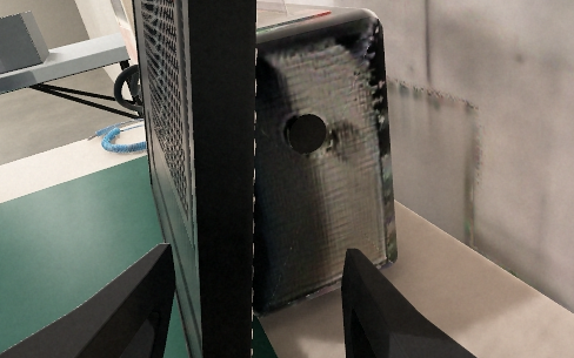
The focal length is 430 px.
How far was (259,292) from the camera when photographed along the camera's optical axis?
0.216 m

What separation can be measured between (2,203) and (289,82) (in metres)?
0.402

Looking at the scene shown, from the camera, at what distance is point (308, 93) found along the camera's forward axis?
183 millimetres

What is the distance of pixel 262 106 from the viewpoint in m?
0.178

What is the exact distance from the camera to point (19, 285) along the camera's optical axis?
305 millimetres

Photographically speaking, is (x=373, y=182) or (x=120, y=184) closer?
(x=373, y=182)

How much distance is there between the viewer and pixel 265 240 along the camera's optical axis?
204mm

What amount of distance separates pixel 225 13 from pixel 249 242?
0.126ft

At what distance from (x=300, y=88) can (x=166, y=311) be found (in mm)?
110

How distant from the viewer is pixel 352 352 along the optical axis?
0.098 m

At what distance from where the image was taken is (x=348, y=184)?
0.209 meters

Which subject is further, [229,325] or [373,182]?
[373,182]

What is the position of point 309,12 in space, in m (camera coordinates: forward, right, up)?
(0.193, 0.010, 0.075)

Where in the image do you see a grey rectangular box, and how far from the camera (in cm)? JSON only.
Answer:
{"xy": [26, 41], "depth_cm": 146.0}

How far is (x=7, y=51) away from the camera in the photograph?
1.448 metres

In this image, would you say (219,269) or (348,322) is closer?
(219,269)

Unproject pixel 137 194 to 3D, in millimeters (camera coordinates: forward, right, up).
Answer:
(402, -140, -14)

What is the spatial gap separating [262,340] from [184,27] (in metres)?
0.158
